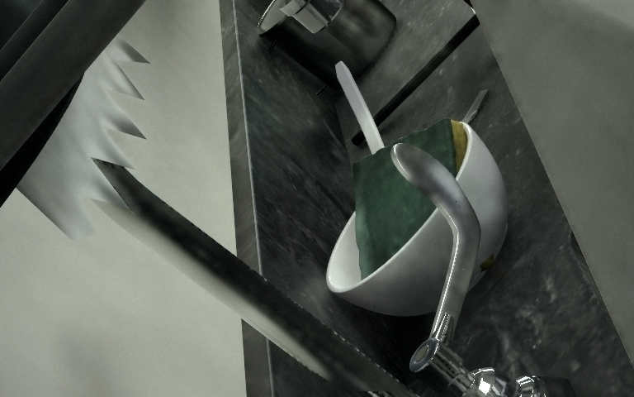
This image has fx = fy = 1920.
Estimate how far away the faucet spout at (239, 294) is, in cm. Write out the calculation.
Real size ≈ 1.7 cm
Opposite edges: (229, 309), (257, 272)
Size in the image = sqrt((257 - 229)^2 + (309 - 272)^2) = 46 px
Depth = focal length * real size / size in the image = 1920 * 1.7 / 46 = 71.0 cm
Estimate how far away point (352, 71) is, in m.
1.482
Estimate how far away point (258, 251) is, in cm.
100.7
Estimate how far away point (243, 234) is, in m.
1.050
